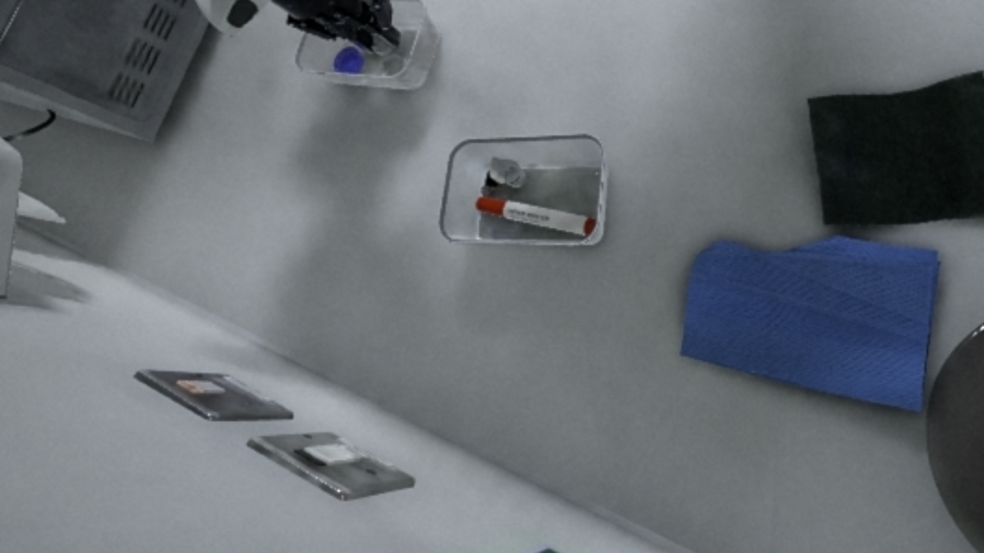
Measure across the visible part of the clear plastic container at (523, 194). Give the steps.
Actual size ≈ 11.3 cm
Opposite edges: (522, 244), (525, 135)
Size in pixels = √((525 − 522)² + (244 − 135)²) = 109 px
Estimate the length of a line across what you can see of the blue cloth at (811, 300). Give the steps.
Actual size ≈ 12.4 cm
Opposite edges: (799, 385), (820, 239)
Size in pixels = √((820 − 799)² + (385 − 239)²) = 148 px
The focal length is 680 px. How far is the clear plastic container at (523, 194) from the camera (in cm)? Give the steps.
Distance from the camera = focal length × actual size / size in pixels = 680 × 11.3 / 109 = 70.5 cm
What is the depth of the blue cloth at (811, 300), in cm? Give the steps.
Distance from the camera = focal length × actual size / size in pixels = 680 × 12.4 / 148 = 57.0 cm
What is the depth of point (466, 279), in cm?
70.8
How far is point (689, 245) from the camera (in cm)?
63.6
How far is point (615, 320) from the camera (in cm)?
63.9
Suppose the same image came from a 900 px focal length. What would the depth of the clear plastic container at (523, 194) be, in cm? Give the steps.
Distance from the camera = focal length × actual size / size in pixels = 900 × 11.3 / 109 = 93.3 cm
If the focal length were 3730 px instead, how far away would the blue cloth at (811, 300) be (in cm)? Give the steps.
Distance from the camera = focal length × actual size / size in pixels = 3730 × 12.4 / 148 = 312.5 cm
